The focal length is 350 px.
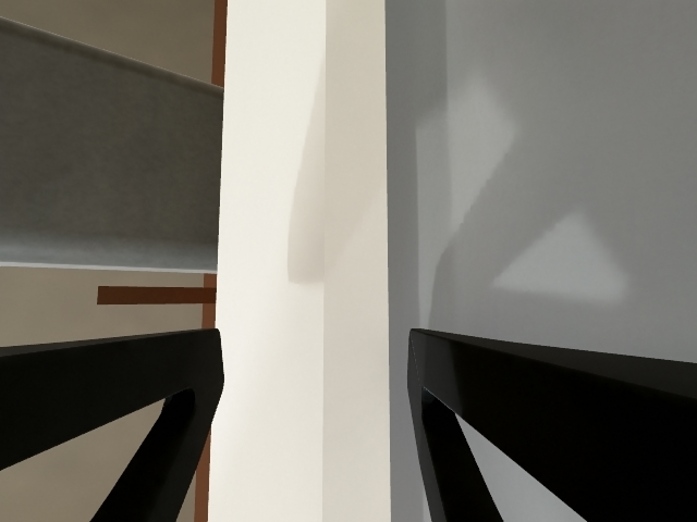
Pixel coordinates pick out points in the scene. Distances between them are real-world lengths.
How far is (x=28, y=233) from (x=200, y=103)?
15.8 cm

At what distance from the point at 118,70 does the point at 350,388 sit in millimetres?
312

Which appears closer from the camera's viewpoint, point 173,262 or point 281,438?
point 281,438

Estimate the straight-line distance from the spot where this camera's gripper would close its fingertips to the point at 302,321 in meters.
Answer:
0.009

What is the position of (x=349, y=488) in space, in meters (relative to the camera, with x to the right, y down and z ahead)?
(0.000, 0.047, 0.073)

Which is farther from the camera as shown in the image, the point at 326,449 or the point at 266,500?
the point at 266,500

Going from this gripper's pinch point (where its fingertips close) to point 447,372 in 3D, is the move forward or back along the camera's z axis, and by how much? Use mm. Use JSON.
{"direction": "back", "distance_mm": 30}

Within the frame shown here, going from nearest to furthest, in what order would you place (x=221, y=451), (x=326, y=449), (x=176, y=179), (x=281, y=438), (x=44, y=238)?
(x=326, y=449)
(x=281, y=438)
(x=221, y=451)
(x=44, y=238)
(x=176, y=179)

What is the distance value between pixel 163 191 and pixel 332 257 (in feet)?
0.832

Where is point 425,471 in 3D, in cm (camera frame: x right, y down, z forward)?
(1.4, 3.7, 6.2)

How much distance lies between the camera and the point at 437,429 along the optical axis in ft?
0.203

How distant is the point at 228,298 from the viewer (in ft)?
0.540

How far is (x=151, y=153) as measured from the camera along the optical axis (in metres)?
0.276

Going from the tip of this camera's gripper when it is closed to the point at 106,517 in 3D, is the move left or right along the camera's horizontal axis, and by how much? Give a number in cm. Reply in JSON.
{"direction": "left", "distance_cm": 2.8}

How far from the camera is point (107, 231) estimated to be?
0.256m

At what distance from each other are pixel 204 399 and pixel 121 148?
267 mm

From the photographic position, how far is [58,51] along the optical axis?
0.248m

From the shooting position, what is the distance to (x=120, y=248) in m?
0.262

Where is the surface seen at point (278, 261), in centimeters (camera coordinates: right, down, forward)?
(-2.0, 0.0, 10.2)

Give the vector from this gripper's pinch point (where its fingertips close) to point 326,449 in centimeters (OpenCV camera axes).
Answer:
(0.3, 1.7, -0.8)

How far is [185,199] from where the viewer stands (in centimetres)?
28.8

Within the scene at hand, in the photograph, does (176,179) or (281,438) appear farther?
(176,179)

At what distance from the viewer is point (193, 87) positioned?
11.74 inches

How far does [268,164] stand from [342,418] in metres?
0.081

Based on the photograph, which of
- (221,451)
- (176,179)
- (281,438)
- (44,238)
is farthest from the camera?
(176,179)

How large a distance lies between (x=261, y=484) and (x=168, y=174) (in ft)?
0.826

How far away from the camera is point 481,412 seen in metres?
0.039
